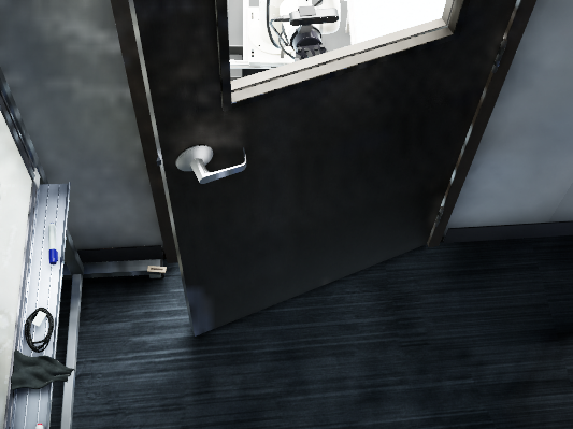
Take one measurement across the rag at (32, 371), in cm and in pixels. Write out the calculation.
True size: about 12.5 cm
Edge pixels: (12, 369), (68, 376)
Apparent size = sqrt((68 - 12)^2 + (376 - 369)^2) = 56 px
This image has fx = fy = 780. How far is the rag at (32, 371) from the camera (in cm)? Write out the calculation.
Depth = focal length * true size / apparent size = 780 * 12.5 / 56 = 174.1 cm
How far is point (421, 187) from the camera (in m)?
2.508
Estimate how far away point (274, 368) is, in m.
2.631
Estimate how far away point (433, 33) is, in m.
1.871
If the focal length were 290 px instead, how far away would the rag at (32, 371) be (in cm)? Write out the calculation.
Depth = focal length * true size / apparent size = 290 * 12.5 / 56 = 64.7 cm
